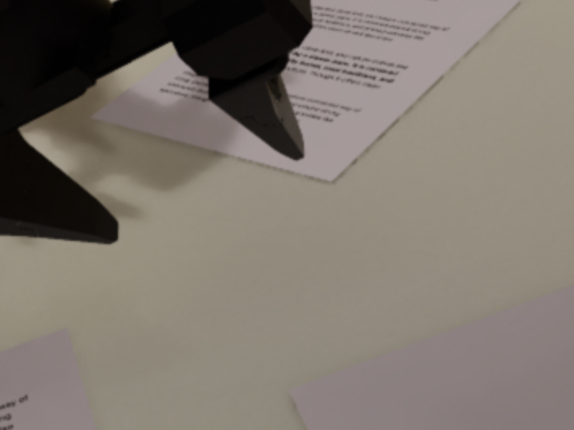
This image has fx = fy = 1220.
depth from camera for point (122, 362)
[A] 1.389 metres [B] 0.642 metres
B
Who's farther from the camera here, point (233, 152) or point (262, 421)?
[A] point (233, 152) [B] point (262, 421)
A
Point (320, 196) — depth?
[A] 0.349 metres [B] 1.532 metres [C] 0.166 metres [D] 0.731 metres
D
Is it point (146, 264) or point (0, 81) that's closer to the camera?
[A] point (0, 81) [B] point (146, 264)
A
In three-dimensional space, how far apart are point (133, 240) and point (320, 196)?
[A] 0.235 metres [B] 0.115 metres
B
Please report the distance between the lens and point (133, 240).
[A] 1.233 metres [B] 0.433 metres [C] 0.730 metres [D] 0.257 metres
C
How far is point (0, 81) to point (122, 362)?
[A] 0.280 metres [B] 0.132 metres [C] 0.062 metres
A
